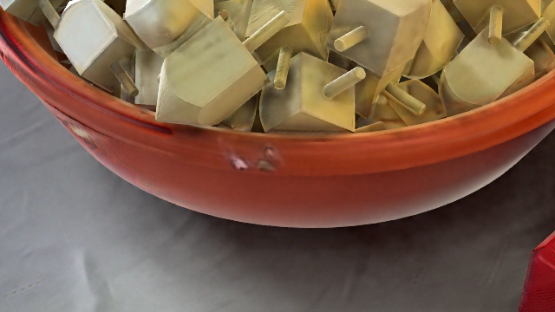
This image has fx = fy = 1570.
What's the length of the vector from the orange basin at (298, 197) to the spot at pixel (75, 198)? I need it in cm. Round it. Digits only.
Answer:
18
What's the length of the vector from the spot at pixel (508, 309) to the spot at pixel (368, 188)? I need it in cm. Round it. Digits only.
Answer:
12
What's the length of the vector from the spot at pixel (257, 252) to the spot at pixel (161, 97)? I need it in cm. Round it. Digits only.
Answer:
16
What's the length of the vector from the spot at pixel (156, 209) to the spot at pixel (159, 243)? I need it in cm. Round it. Digits only.
Answer:
3
Tell me the distance from the viewpoint to the orange basin at (298, 197). I need it in cm. Round it. Digits only.
Answer:
85
Estimate depth: the spot at pixel (508, 309). I need it in cm. Round it. Digits only.
Answer:
91
What's the depth of the spot at pixel (156, 209) in this frame? I need it in cm. Round it. Digits only.
Answer:
96
